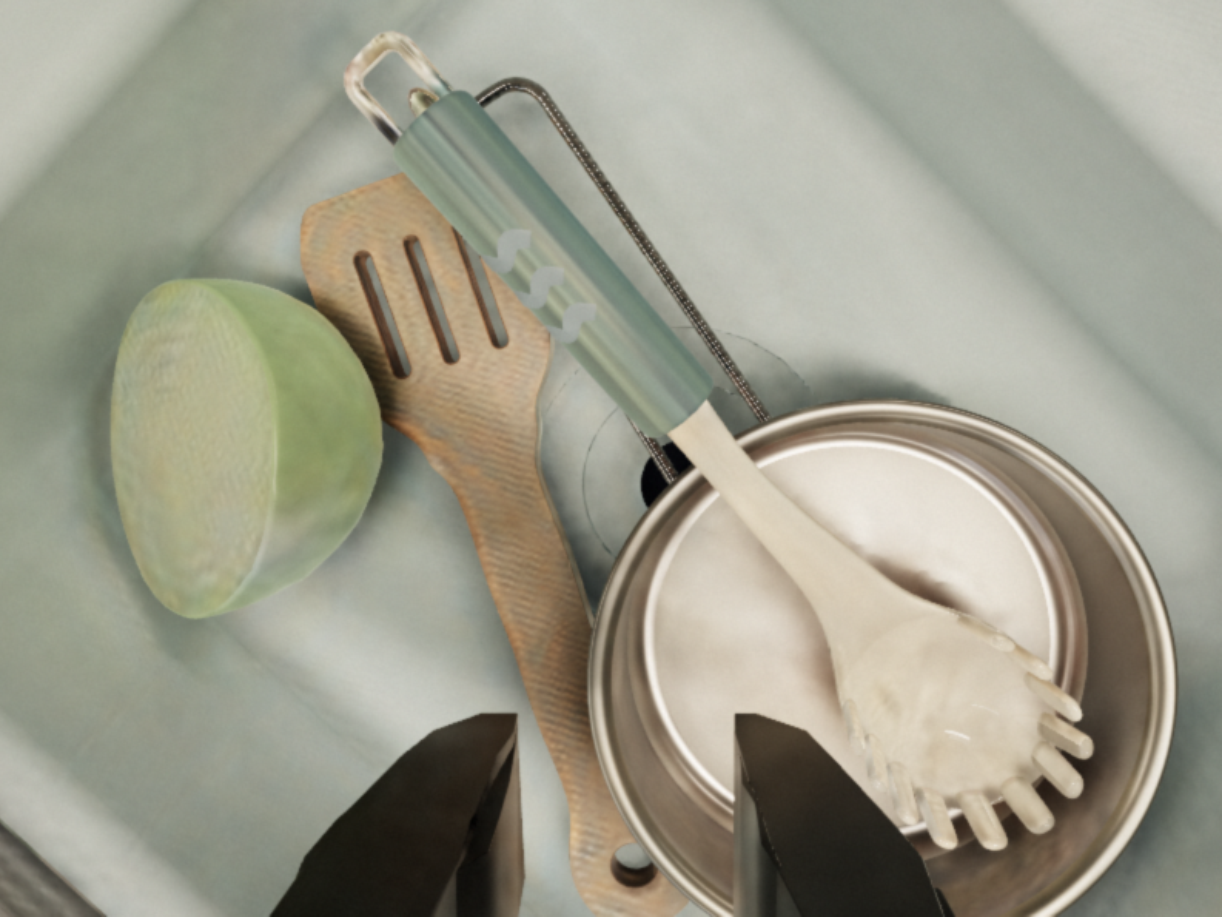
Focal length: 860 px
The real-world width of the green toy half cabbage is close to 50 millimetres.
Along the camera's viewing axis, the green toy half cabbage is 131 millimetres out.
